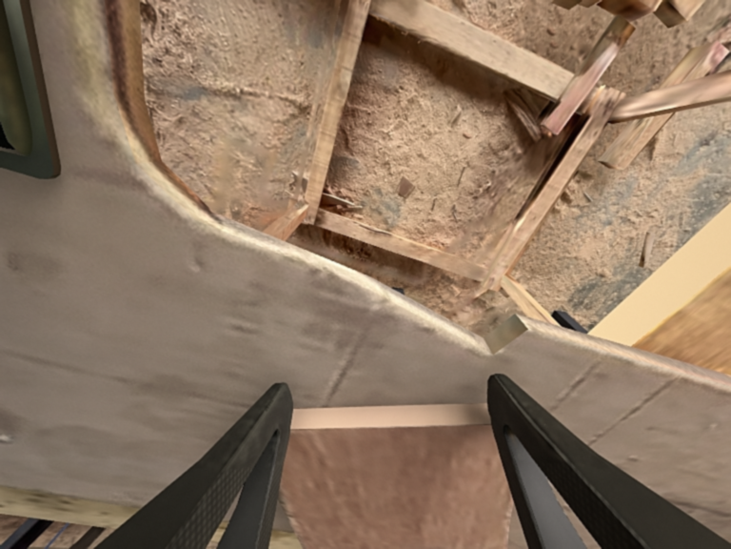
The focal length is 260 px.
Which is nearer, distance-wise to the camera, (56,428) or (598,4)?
(56,428)

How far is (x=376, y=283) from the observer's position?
87 mm

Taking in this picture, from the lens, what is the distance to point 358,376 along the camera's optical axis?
0.097 m

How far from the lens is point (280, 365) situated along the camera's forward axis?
95 millimetres

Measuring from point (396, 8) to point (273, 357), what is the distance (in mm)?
791

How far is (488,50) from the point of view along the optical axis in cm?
60.3

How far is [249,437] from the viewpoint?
69 millimetres

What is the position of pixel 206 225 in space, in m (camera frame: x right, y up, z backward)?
(-0.044, 0.014, -0.071)

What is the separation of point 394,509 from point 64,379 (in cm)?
15.2

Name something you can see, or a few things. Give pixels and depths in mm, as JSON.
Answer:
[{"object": "slat", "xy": [555, 126], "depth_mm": 654}, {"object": "wooden plank", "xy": [638, 138], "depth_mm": 651}]

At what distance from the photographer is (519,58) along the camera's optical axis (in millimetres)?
609

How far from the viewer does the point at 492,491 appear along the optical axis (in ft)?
0.380

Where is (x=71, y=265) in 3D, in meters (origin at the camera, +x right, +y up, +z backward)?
(-0.088, 0.003, -0.077)

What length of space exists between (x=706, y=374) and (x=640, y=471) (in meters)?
0.061

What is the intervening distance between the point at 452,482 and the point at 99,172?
6.50 inches

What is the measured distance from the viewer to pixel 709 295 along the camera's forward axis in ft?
0.379

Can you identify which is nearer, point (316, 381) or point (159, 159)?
point (159, 159)

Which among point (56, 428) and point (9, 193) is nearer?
point (9, 193)
